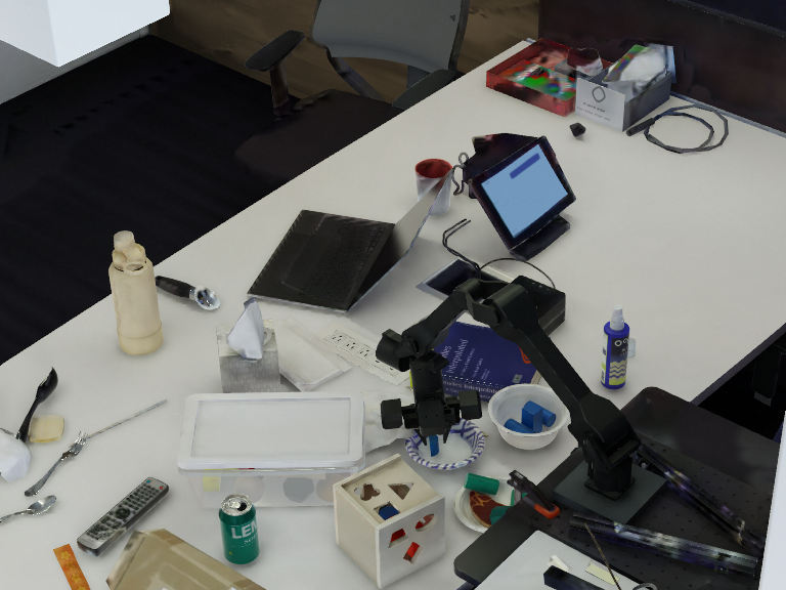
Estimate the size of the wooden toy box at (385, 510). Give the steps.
True span ≈ 19.5 cm
Edge pixels: (364, 470), (416, 569)
Span in the image = sqrt((416 - 364)^2 + (569 - 470)^2) = 112 px
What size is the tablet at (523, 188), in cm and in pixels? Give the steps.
True span ≈ 21.8 cm
Edge pixels: (506, 158), (555, 240)
Span in the image = sqrt((555 - 506)^2 + (240 - 158)^2) = 96 px
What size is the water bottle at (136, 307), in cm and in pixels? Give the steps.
True span ≈ 26.9 cm
Edge pixels: (125, 230), (143, 354)
Span in the image = sqrt((143 - 125)^2 + (354 - 230)^2) = 125 px
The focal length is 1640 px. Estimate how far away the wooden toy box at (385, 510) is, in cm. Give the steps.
Distance = focal length * true span / span in the image = 1640 * 19.5 / 112 = 285.5 cm
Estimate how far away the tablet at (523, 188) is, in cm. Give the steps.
Distance = focal length * true span / span in the image = 1640 * 21.8 / 96 = 372.4 cm
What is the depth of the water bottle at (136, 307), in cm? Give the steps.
Distance = focal length * true span / span in the image = 1640 * 26.9 / 125 = 352.9 cm
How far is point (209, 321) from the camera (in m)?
3.479
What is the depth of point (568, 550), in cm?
269.0
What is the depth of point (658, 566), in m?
2.651
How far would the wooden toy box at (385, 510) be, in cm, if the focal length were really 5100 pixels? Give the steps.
Distance = focal length * true span / span in the image = 5100 * 19.5 / 112 = 887.9 cm
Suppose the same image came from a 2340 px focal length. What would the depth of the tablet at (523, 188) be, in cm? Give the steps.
Distance = focal length * true span / span in the image = 2340 * 21.8 / 96 = 531.4 cm
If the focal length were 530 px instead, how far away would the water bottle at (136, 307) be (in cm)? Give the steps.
Distance = focal length * true span / span in the image = 530 * 26.9 / 125 = 114.1 cm
